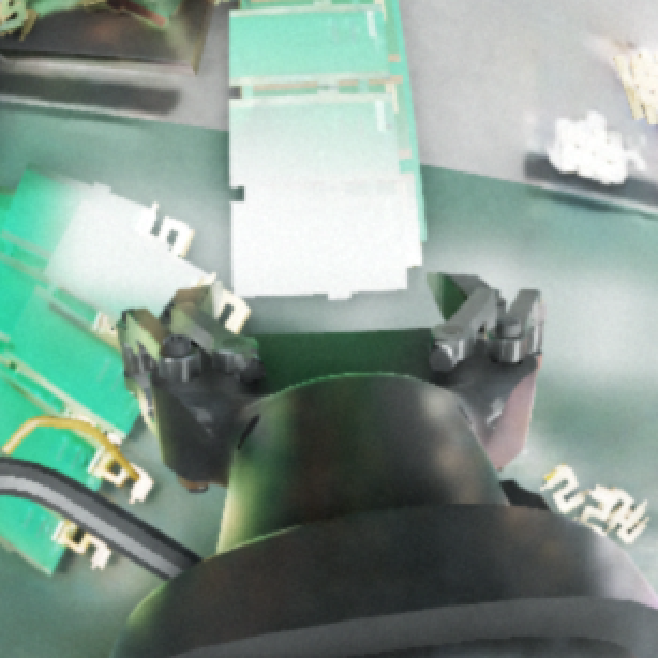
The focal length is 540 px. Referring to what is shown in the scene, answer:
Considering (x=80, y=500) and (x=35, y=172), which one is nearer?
(x=80, y=500)

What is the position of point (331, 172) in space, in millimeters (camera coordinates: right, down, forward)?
(1, -72, 241)

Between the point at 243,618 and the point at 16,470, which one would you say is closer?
the point at 243,618

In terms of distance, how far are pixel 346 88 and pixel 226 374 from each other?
6.91 inches

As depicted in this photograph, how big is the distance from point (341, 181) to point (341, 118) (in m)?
0.03

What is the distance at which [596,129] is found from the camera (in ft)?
0.84

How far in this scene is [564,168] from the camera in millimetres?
257

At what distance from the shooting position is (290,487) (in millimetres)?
71

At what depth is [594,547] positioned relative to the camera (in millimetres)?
48

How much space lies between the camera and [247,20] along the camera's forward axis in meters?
0.23

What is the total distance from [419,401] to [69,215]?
0.23 m

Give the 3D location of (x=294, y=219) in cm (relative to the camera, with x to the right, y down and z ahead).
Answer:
(-1.6, -5.0, 24.2)

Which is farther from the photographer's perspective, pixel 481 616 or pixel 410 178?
pixel 410 178

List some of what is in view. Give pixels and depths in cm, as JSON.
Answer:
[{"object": "green circuit board panel", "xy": [354, 136], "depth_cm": 24.1}, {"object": "dark box", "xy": [58, 35], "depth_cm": 22.7}]

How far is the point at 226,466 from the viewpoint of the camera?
0.11 meters

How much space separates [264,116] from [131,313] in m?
0.14

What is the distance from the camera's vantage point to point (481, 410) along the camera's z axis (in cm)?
11.1

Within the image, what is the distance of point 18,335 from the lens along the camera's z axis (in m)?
0.25
